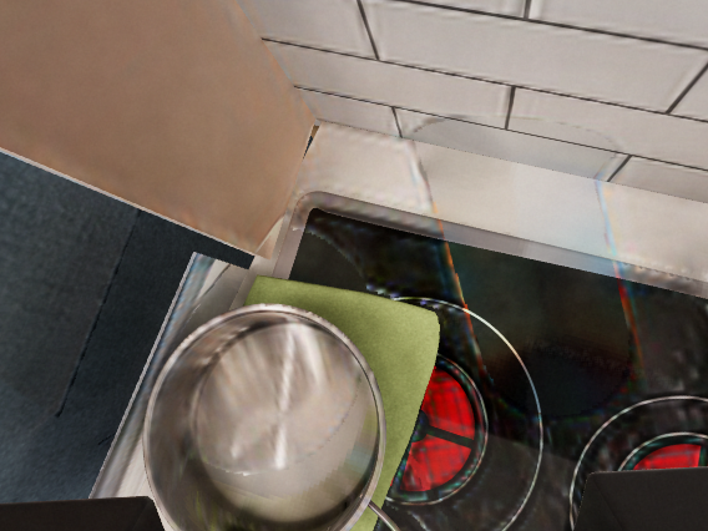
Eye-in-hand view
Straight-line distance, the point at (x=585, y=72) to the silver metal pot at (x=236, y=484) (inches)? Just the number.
8.5
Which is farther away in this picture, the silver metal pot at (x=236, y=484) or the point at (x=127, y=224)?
point at (x=127, y=224)
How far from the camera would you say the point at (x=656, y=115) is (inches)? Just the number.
6.4
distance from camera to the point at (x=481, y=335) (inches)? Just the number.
9.0
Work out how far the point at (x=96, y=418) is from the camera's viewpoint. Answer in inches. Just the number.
16.1
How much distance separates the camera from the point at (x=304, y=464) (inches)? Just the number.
9.3
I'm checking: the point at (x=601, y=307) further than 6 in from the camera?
Yes
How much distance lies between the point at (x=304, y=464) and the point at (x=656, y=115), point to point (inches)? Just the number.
7.7
